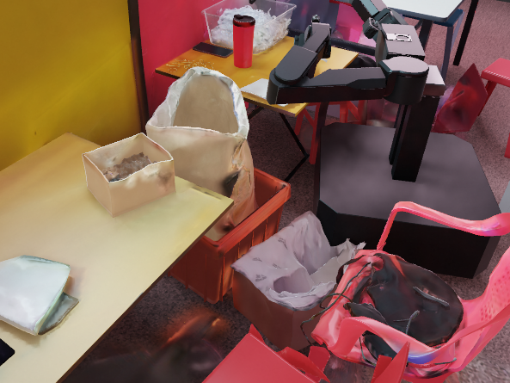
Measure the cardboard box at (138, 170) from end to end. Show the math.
Actual size ~ 24.4 cm
Edges: (87, 189), (172, 159)
Apparent size = sqrt((172 - 87)**2 + (189 - 159)**2) = 90 px
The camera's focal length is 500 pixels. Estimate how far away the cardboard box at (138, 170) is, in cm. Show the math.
Distance = focal length * actual size / apparent size = 500 * 24.4 / 90 = 135.6 cm
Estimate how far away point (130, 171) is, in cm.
134.6
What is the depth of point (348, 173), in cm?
188.9
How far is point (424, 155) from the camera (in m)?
1.989
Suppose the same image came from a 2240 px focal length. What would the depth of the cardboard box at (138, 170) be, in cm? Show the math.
Distance = focal length * actual size / apparent size = 2240 * 24.4 / 90 = 607.3 cm
